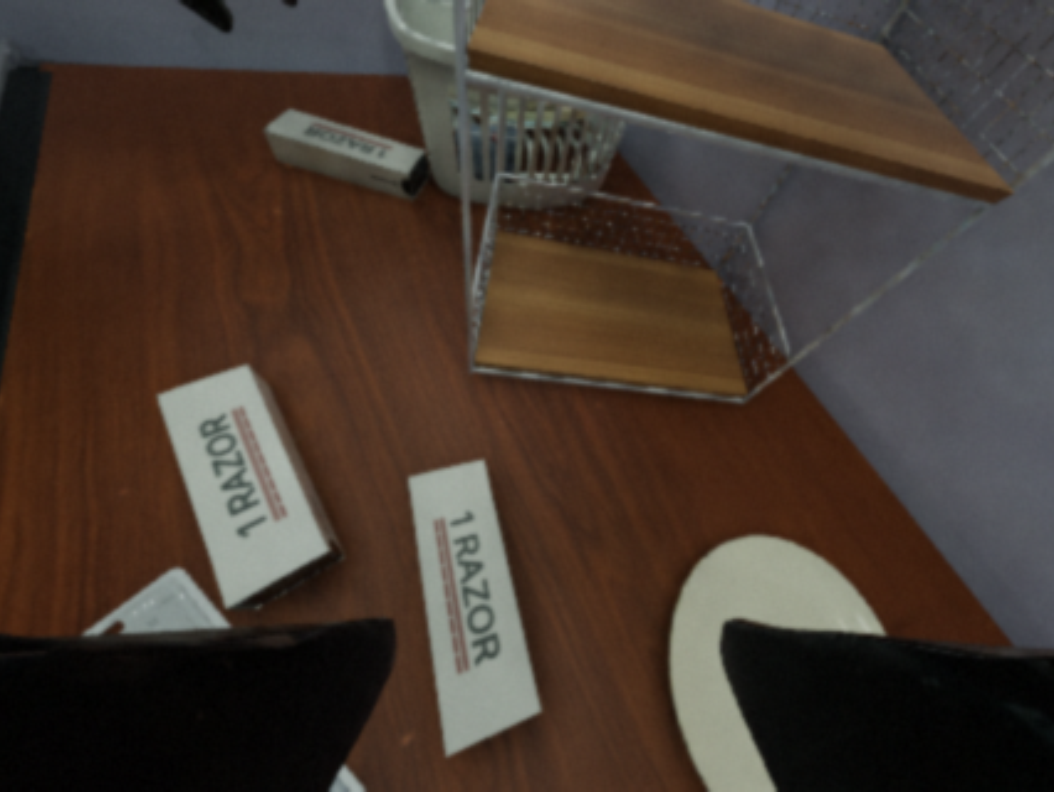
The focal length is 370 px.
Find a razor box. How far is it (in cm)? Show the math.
Location: (216, 429)
Edge pixels: (215, 374), (287, 591)
Apparent size = sqrt((287 - 215)^2 + (591 - 374)^2) = 229 px
Actual size ≈ 16.9 cm
Distance = focal length * actual size / apparent size = 370 * 16.9 / 229 = 27.3 cm
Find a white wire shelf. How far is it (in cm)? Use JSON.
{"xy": [518, 90], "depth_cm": 16.8}
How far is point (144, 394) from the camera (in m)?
0.294
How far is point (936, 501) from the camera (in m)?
0.369
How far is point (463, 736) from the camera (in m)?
0.211
